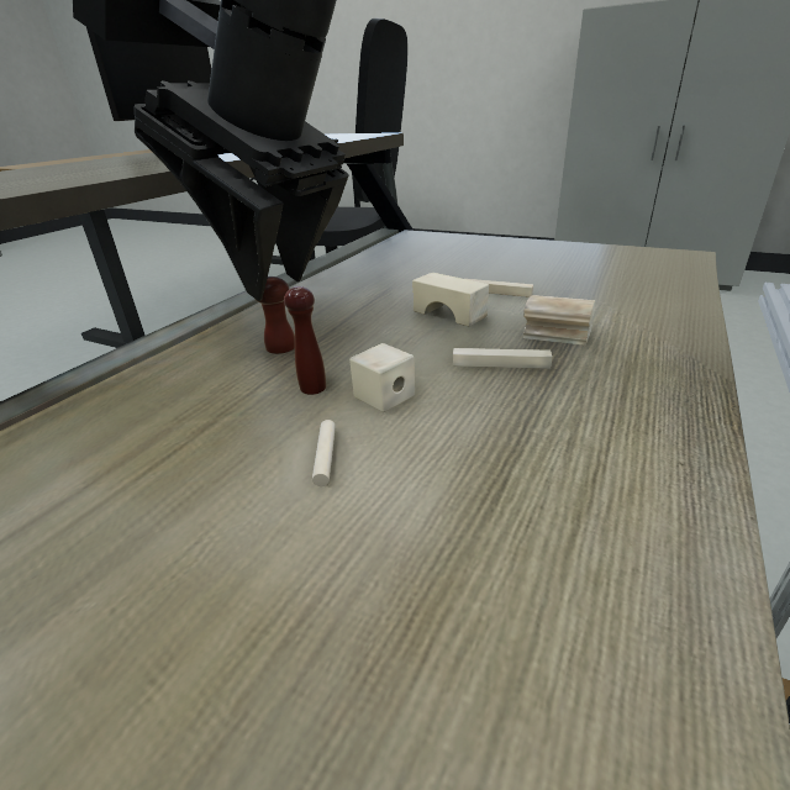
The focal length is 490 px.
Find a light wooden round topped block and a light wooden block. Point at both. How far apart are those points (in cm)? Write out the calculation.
Light wooden round topped block: pixel (559, 321), depth ≈ 37.8 cm
Light wooden block: pixel (473, 300), depth ≈ 40.6 cm
Gap across the image ≈ 6.6 cm
Depth gap = 40.6 - 37.8 = 2.8 cm
Distance = √(gap across the image² + depth gap²) = √(6.6² + 2.8²) = 7.2 cm
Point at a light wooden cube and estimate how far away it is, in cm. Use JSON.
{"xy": [394, 372], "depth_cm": 29.9}
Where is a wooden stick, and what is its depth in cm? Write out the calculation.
Location: (468, 361)
Opposite edges: (453, 356), (551, 359)
Span in pixels = √((551 - 453)² + (359 - 356)²) = 98 px
Real span ≈ 6.8 cm
Distance from the camera = focal length · real span / span in pixels = 490 · 6.8 / 98 = 34.0 cm
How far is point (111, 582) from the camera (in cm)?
20.4
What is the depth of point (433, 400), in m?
0.32
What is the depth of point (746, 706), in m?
0.15
